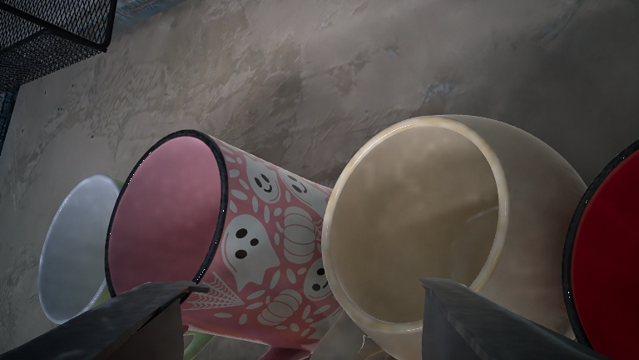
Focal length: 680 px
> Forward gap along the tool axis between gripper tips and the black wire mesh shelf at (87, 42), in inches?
Around 15.4 inches to go.
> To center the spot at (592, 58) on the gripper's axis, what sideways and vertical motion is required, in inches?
The in-plane displacement from the gripper axis to the spot at (592, 58) amounts to 5.1 inches right and 0.8 inches down.
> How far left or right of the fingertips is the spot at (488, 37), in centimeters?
9.2 centimeters right to line up with the spot at (488, 37).
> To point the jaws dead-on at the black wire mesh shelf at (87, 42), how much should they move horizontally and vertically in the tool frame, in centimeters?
The in-plane displacement from the gripper axis to the black wire mesh shelf at (87, 42) amounts to 16.0 centimeters left and 4.9 centimeters down.
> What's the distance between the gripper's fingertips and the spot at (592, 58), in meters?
0.264 meters, roughly.
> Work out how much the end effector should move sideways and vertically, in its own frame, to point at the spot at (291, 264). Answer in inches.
The sideways and vertical offset from the gripper's axis to the spot at (291, 264) is 0.4 inches left and 3.8 inches down.
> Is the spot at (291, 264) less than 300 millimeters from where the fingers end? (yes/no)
Yes
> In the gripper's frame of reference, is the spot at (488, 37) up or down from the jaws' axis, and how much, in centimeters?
The up/down offset of the spot at (488, 37) from the tool axis, in the end effector's frame, is 2.0 centimeters down.
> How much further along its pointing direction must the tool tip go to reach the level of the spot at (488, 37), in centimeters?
That'd be 27.7 centimeters.
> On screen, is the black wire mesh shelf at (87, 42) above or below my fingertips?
In the shot, the black wire mesh shelf at (87, 42) is above the fingertips.
